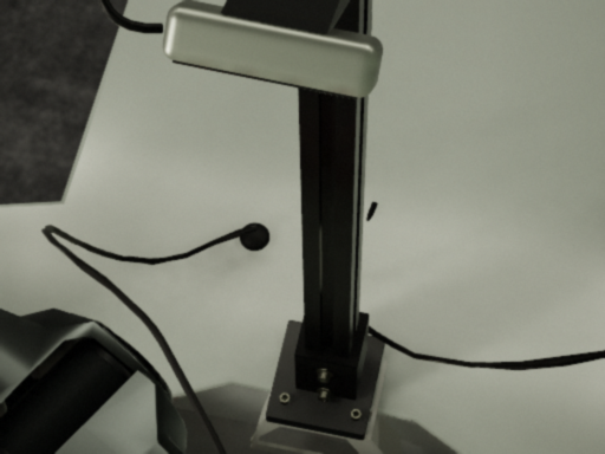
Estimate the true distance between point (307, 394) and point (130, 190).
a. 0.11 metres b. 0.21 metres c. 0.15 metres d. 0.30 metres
b
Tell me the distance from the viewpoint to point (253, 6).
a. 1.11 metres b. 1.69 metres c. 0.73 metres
c
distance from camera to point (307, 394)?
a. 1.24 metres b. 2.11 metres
a
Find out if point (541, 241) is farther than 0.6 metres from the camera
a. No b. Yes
b
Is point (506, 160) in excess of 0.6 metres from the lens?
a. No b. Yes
b
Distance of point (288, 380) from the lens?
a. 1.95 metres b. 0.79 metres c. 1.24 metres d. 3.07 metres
c
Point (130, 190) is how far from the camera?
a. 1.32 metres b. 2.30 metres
a
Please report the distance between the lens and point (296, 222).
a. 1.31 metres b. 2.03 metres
a
